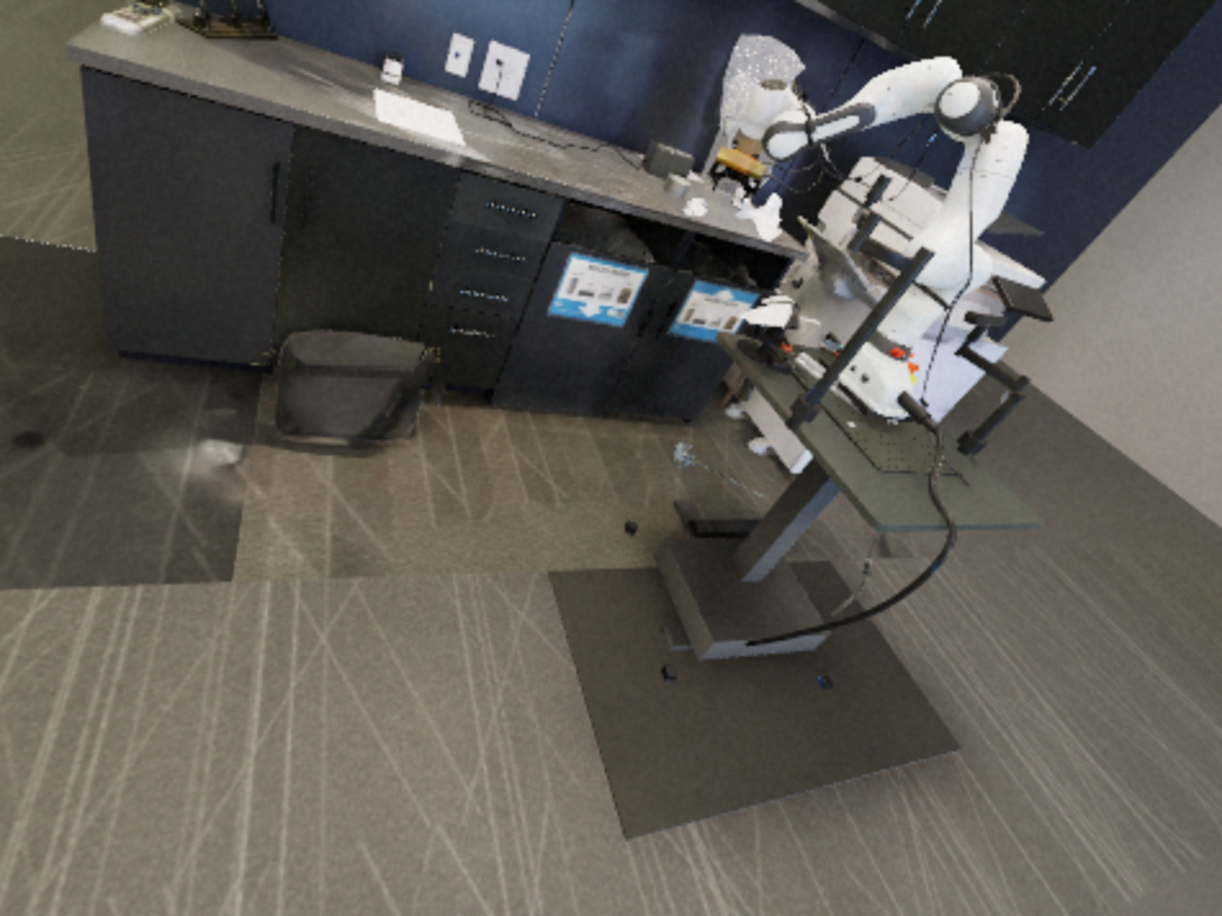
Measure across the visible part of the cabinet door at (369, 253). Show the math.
Real size ≈ 39.9 cm
Edge pixels: (283, 244), (436, 260)
Apparent size = √((436 - 283)² + (260 - 244)²) = 154 px
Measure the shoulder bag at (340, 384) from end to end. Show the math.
Real size ≈ 45.9 cm
Edge pixels: (278, 381), (442, 391)
Apparent size = √((442 - 278)² + (391 - 381)²) = 164 px
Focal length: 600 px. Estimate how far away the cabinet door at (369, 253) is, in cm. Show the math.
Distance from the camera = focal length × real size / apparent size = 600 × 39.9 / 154 = 155.5 cm
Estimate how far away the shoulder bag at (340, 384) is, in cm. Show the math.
Distance from the camera = focal length × real size / apparent size = 600 × 45.9 / 164 = 167.9 cm
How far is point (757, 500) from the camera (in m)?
2.331
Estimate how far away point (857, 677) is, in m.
1.802
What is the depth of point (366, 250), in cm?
165.2
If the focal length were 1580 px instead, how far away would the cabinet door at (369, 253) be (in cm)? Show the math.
Distance from the camera = focal length × real size / apparent size = 1580 × 39.9 / 154 = 409.4 cm
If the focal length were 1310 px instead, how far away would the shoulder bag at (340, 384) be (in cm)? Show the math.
Distance from the camera = focal length × real size / apparent size = 1310 × 45.9 / 164 = 366.6 cm
